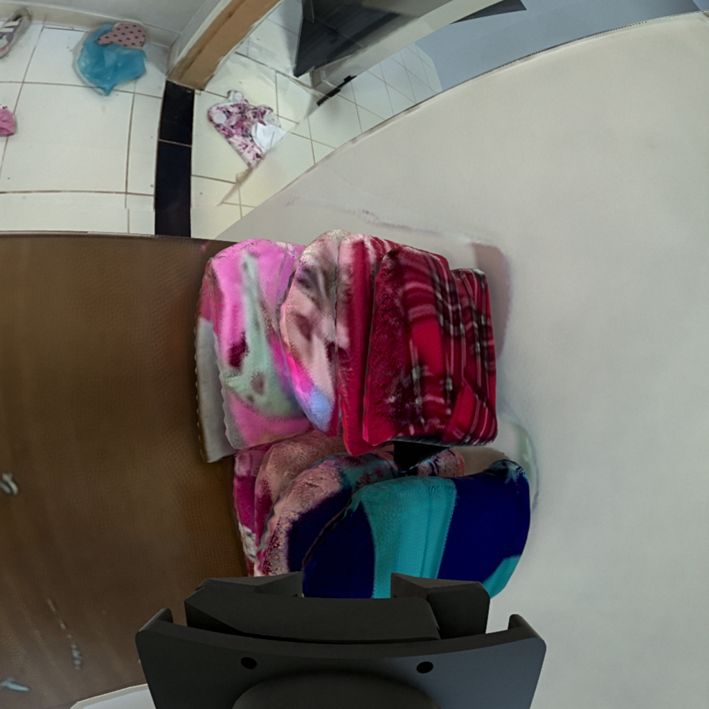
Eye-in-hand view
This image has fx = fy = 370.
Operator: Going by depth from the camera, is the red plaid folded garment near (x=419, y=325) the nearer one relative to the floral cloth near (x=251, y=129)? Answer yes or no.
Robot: yes
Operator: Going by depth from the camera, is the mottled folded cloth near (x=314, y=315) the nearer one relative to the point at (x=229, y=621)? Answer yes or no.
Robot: no
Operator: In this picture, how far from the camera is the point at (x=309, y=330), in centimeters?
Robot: Maybe 22.8 cm.
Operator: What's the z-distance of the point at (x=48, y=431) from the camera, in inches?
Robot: Roughly 7.6 in from the viewpoint.
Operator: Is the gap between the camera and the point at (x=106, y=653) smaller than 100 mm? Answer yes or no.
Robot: no
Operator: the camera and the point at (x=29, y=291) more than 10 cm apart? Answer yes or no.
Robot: yes
